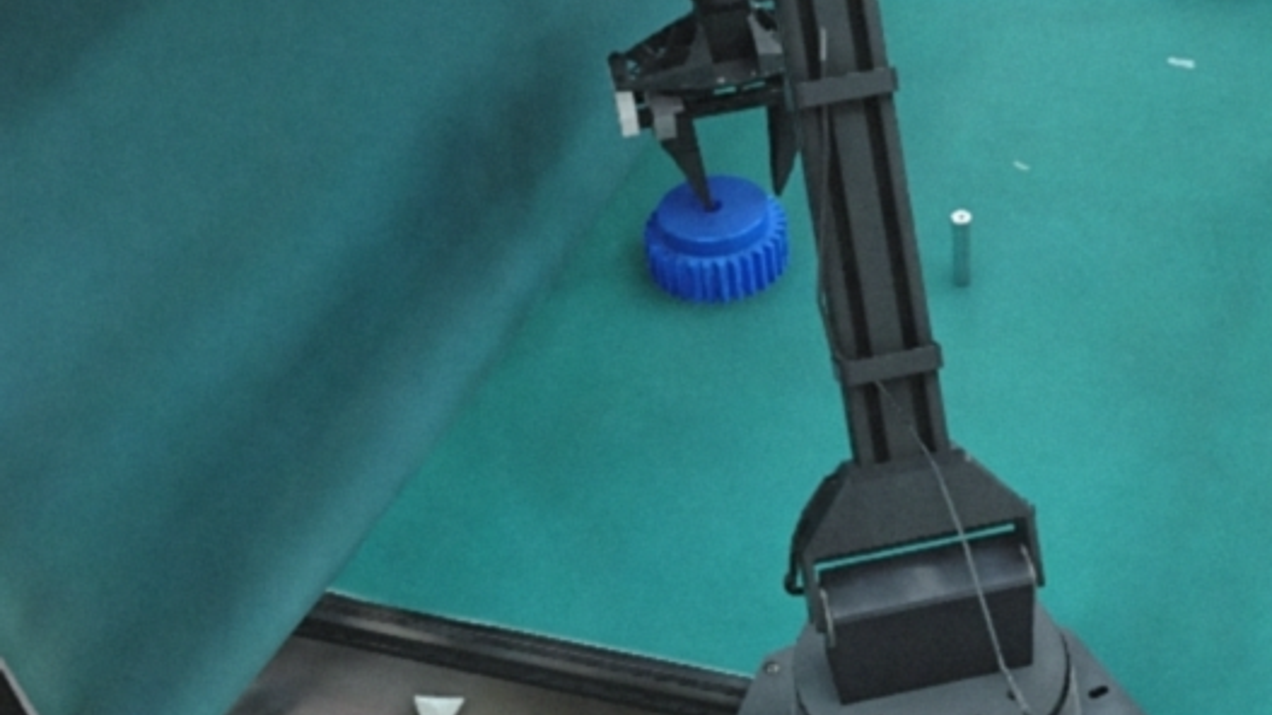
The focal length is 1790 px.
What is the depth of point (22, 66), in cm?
77.1
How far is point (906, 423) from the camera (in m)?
0.755
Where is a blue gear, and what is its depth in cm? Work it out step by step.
Pixel: (677, 242)
Endpoints: (647, 251), (786, 228)
Apparent size = √((786 - 647)² + (251 - 228)²) = 141 px
Actual size ≈ 9.5 cm
Distance from the camera = focal length × actual size / apparent size = 1790 × 9.5 / 141 = 120.6 cm
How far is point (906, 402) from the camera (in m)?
0.753
